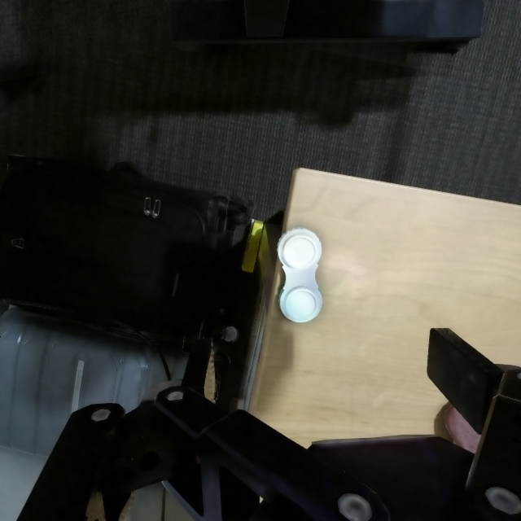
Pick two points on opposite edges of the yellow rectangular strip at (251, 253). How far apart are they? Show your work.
Physical size ≈ 13.7 cm
Edge pixels: (247, 271), (259, 221)
Apparent size = √((259 - 247)² + (271 - 221)²) = 51 px
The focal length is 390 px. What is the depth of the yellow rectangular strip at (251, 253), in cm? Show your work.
Distance from the camera = focal length · physical size / apparent size = 390 · 13.7 / 51 = 104.8 cm
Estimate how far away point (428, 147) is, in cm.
101.1
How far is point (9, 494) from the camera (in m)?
0.887
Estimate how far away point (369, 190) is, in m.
0.275
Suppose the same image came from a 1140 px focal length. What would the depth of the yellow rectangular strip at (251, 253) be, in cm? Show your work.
Distance from the camera = focal length · physical size / apparent size = 1140 · 13.7 / 51 = 306.2 cm
